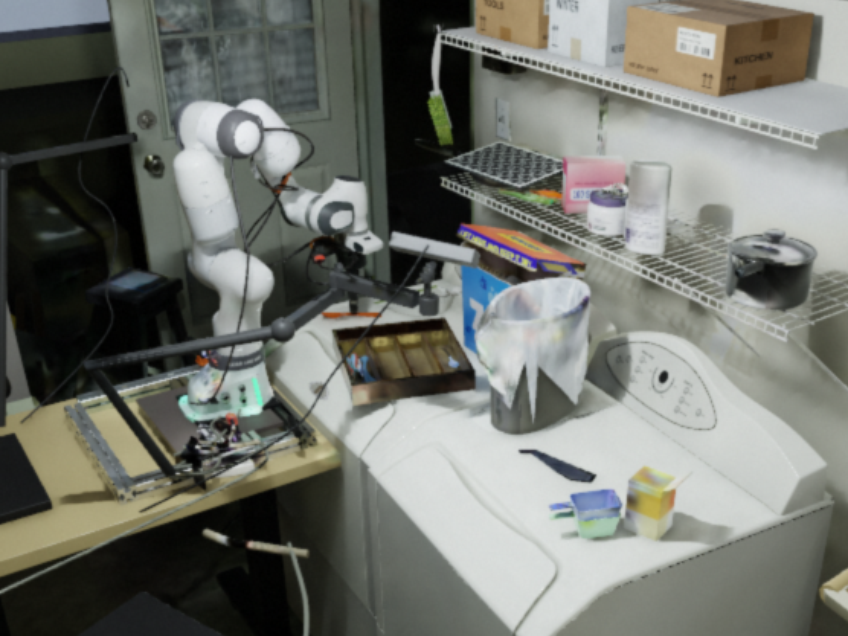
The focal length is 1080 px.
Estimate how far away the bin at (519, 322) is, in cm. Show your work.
True size ≈ 33.6 cm
Edges: (532, 280), (532, 432)
Size in the image = 432 - 280 = 152 px
Depth = focal length · true size / size in the image = 1080 · 33.6 / 152 = 238.7 cm
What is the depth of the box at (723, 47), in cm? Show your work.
True size ≈ 37.9 cm
Edges: (625, 33), (806, 59)
Size in the image = √((806 - 625)² + (59 - 33)²) = 183 px
Depth = focal length · true size / size in the image = 1080 · 37.9 / 183 = 223.7 cm
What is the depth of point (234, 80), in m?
3.71
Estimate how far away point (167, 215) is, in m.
3.77
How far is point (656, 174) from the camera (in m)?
2.35
